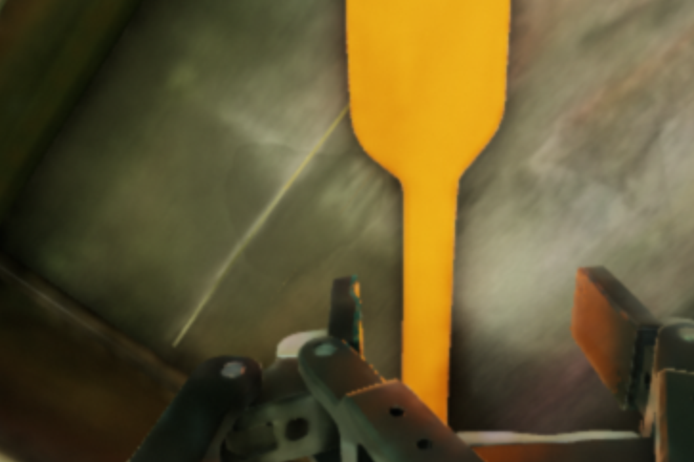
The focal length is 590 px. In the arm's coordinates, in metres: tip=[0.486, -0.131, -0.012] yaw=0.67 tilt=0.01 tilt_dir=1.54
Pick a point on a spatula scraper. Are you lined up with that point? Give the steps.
Spatula scraper: pixel (440, 104)
Where the gripper would land: (433, 227)
Offset right in the picture: about 0.002 m
Offset up in the picture: about 0.047 m
Picture right, in the arm's axes = (cos(yaw), sin(yaw)) = (cos(0.67), sin(0.67)) = (0.784, 0.621)
Picture up, in the arm's axes = (-sin(yaw), cos(yaw)) = (-0.621, 0.784)
Move = offset right * picture right + offset up * picture up = 0.002 * (0.784, 0.621) + 0.047 * (-0.621, 0.784) = (-0.028, 0.038) m
Goal = tip + move = (0.486, -0.131) + (-0.028, 0.038) = (0.458, -0.093) m
Length of the move = sqrt((-0.028)^2 + 0.038^2) = 0.047 m
Lined up (within 0.02 m)? 0.047 >= 0.02, so no
